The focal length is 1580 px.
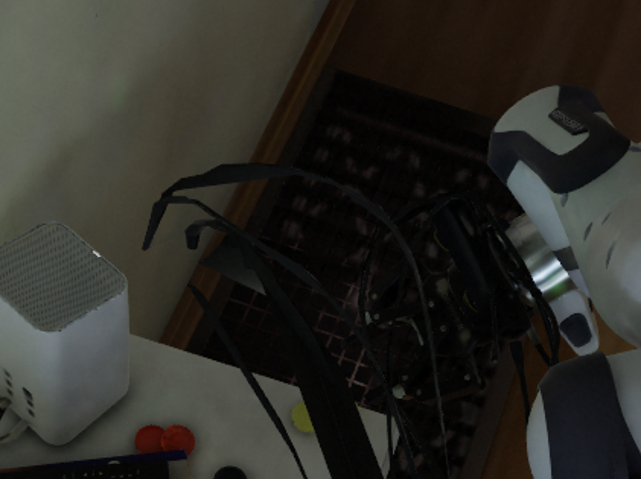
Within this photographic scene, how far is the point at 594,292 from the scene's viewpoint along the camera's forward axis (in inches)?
39.20

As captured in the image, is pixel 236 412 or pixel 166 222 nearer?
pixel 236 412

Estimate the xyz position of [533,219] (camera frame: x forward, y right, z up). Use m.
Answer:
(1.270, 0.170, 0.016)

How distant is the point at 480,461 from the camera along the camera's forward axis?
2212mm

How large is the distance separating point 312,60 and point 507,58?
0.34 m

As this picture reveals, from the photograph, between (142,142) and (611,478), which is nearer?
(611,478)

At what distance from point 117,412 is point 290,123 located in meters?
1.07

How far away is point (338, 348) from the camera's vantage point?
7.546 ft

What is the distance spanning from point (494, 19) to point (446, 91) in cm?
19.3

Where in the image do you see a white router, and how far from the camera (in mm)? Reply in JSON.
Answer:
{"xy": [32, 338], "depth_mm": 1315}

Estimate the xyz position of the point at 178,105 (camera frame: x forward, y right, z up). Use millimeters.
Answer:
(1882, -169, 160)

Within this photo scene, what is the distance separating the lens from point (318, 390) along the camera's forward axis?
3.684ft

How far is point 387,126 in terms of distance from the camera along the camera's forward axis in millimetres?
2552

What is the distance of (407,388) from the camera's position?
141.7cm

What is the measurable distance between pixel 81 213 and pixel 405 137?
39.08 inches

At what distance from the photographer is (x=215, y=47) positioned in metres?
1.96

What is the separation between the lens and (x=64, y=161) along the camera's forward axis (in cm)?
152.2

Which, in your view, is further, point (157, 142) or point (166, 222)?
point (166, 222)
